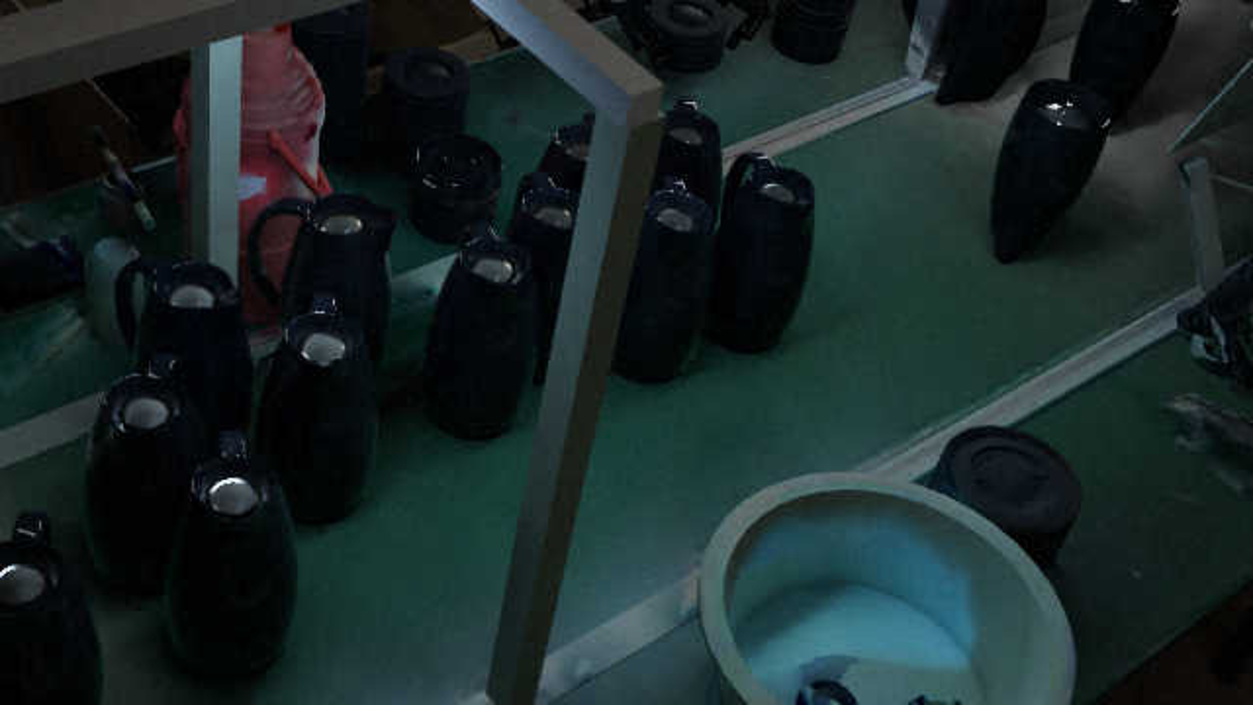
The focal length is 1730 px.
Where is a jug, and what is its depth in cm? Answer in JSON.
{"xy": [316, 445], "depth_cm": 174.1}
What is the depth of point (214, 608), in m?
1.589
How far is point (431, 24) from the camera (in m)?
2.748
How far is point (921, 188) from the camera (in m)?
2.456
